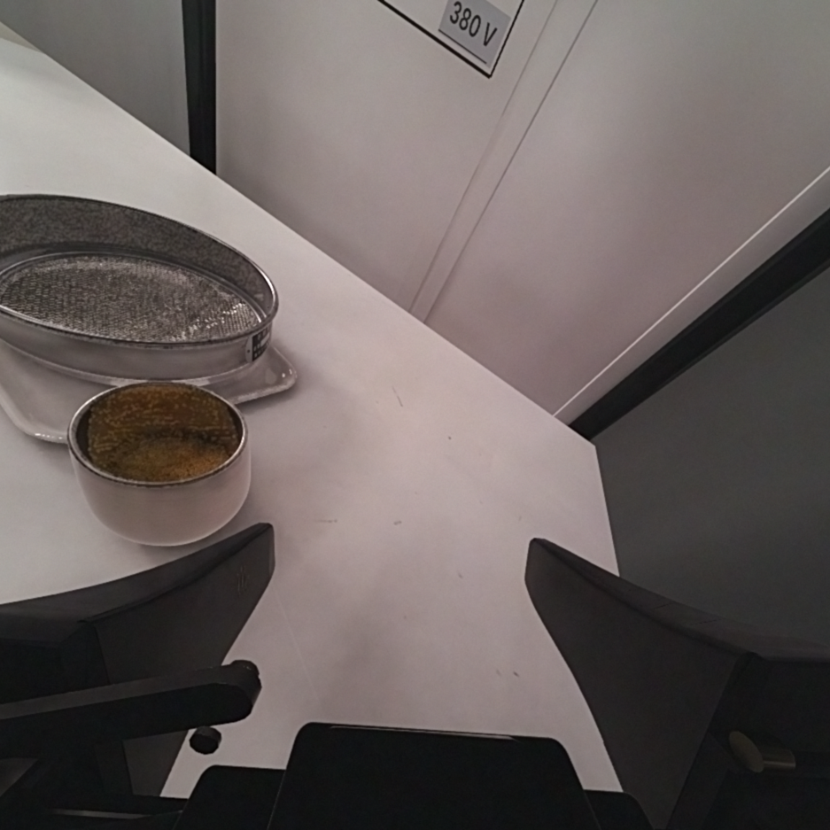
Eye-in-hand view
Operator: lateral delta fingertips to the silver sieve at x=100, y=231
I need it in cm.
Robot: 29.2 to the left
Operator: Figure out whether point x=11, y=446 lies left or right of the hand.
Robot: left
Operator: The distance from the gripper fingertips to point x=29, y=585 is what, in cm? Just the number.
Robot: 18.5
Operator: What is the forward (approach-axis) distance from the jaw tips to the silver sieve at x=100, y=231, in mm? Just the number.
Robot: 213
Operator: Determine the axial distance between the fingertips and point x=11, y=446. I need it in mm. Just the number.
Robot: 59
